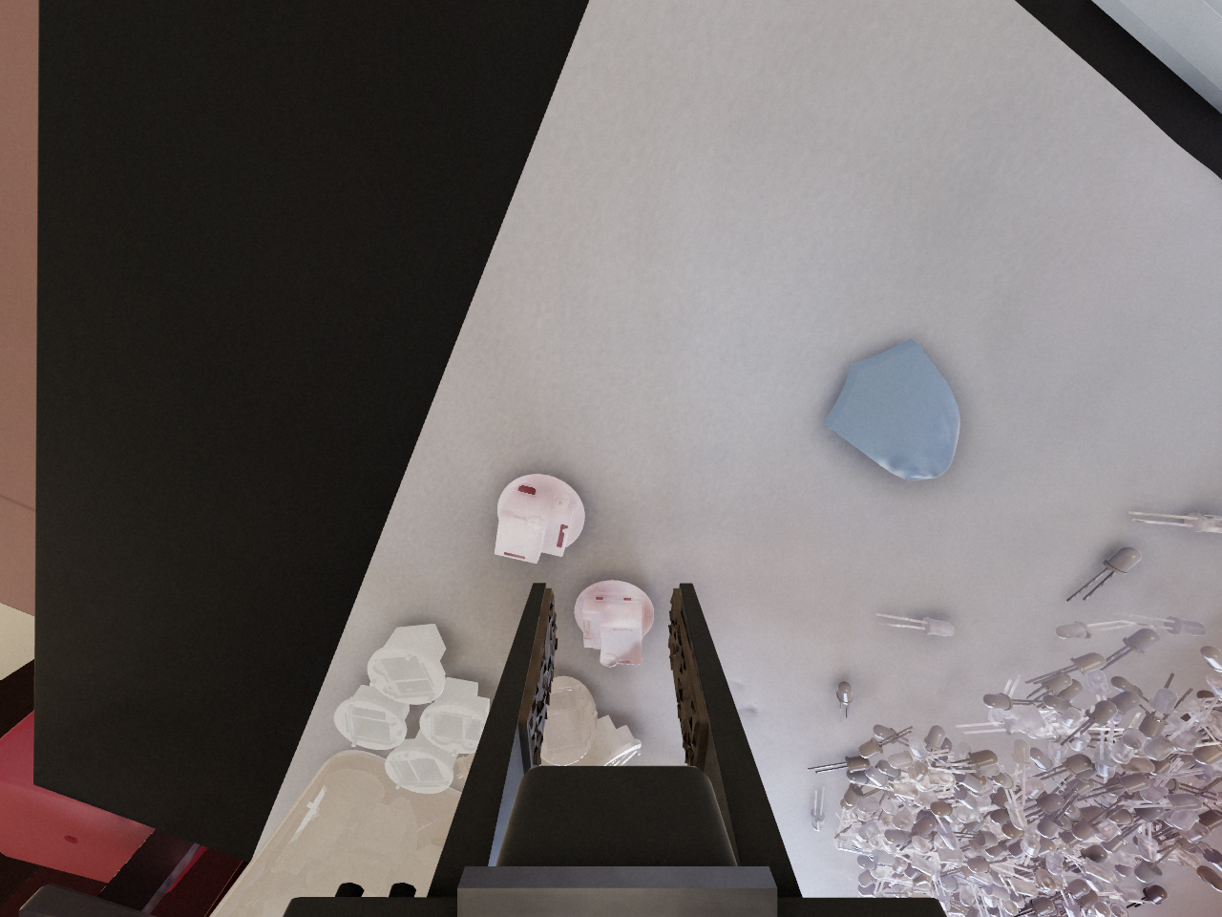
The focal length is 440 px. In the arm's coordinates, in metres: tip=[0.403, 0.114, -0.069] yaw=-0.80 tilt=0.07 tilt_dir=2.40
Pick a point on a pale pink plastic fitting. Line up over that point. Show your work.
Pale pink plastic fitting: pixel (604, 615)
Where the gripper would land: (615, 583)
Offset right in the image ~ -0.003 m
Offset up in the image ~ -0.006 m
Image right, in the arm's axes = (cos(yaw), sin(yaw)) = (cos(-0.80), sin(-0.80)) = (0.697, -0.717)
Image up, in the arm's axes = (-sin(yaw), cos(yaw)) = (0.717, 0.697)
Move = offset right * image right + offset up * image up = -0.003 * (0.697, -0.717) + (-0.006) * (0.717, 0.697) = (-0.006, -0.002) m
New position = tip + move = (0.403, 0.114) + (-0.006, -0.002) = (0.397, 0.112) m
Distance to move = sqrt((-0.006)**2 + (-0.002)**2) = 0.006 m
Already lined up (within 0.02 m)? 0.006 < 0.02, so yes
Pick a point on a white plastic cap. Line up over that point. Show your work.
White plastic cap: pixel (365, 712)
Where the gripper would land: (615, 583)
Offset right in the image ~ -0.102 m
Offset up in the image ~ -0.065 m
Image right, in the arm's axes = (cos(yaw), sin(yaw)) = (cos(-0.80), sin(-0.80)) = (0.697, -0.717)
Image up, in the arm's axes = (-sin(yaw), cos(yaw)) = (0.717, 0.697)
Move = offset right * image right + offset up * image up = -0.102 * (0.697, -0.717) + (-0.065) * (0.717, 0.697) = (-0.118, 0.028) m
New position = tip + move = (0.403, 0.114) + (-0.118, 0.028) = (0.285, 0.142) m
Distance to move = sqrt((-0.118)**2 + 0.028**2) = 0.121 m
Already lined up (within 0.02 m)? 0.121 >= 0.02, so no
